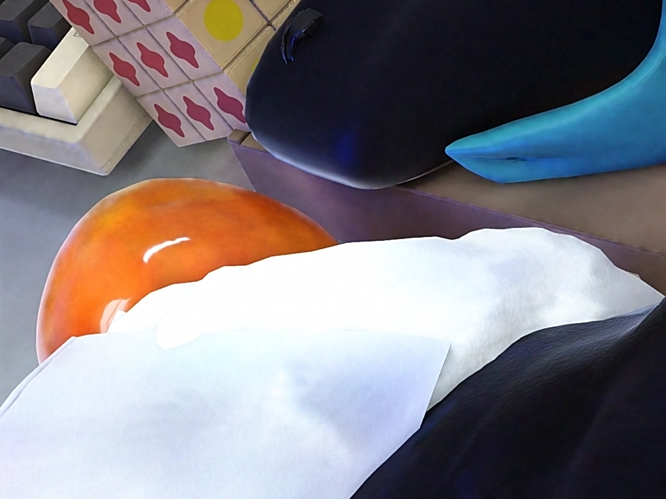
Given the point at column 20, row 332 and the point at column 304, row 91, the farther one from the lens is the point at column 20, row 332.
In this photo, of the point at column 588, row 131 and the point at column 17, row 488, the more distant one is the point at column 588, row 131.
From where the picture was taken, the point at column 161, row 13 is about 43.5 cm away.
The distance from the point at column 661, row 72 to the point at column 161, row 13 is 13.2 cm.
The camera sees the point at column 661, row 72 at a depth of 37.4 cm.
